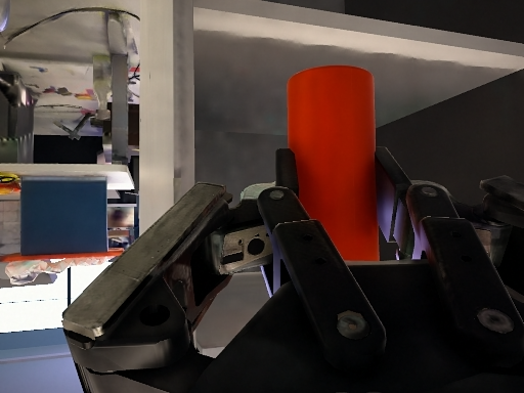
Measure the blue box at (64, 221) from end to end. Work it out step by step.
Real span ~ 26.6 cm
Edges: (64, 176), (64, 253)
Apparent span = 253 - 176 = 77 px
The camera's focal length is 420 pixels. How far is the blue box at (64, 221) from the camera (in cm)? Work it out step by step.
Distance from the camera = focal length * real span / apparent span = 420 * 26.6 / 77 = 145.1 cm
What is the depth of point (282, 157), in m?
0.157
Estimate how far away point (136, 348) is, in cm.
7.9
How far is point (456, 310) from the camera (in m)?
0.079
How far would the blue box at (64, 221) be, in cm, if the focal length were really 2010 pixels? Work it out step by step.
Distance from the camera = focal length * real span / apparent span = 2010 * 26.6 / 77 = 694.4 cm
